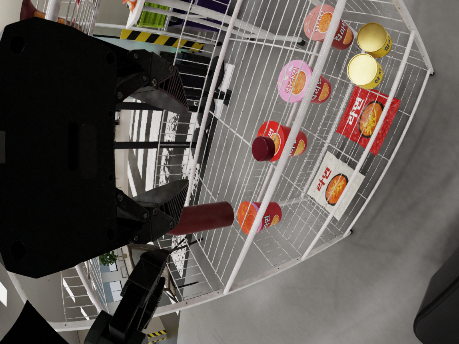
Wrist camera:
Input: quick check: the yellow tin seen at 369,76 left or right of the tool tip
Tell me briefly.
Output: Going by the photo, right.
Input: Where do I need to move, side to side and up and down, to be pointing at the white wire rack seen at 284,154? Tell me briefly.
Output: Go 93 millimetres right and 9 millimetres down.
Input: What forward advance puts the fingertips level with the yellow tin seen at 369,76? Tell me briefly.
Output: It's 245 millimetres.
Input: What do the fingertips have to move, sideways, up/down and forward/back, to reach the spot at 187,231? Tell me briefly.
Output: 63 millimetres left, 139 millimetres down and 125 millimetres forward, gripper frame.
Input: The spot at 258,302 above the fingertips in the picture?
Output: No.
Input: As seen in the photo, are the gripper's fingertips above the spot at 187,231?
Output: Yes.
